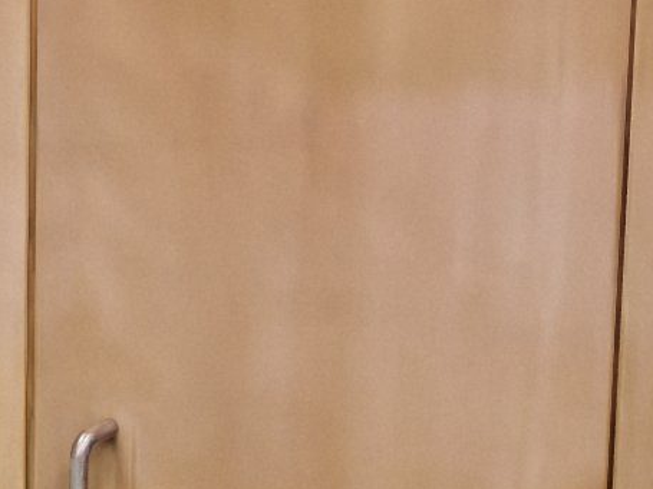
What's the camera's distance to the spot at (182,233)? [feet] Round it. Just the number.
6
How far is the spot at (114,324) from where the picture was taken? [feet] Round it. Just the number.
6
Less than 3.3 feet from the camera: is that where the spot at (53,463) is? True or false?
False.
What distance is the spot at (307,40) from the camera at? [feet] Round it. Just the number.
5
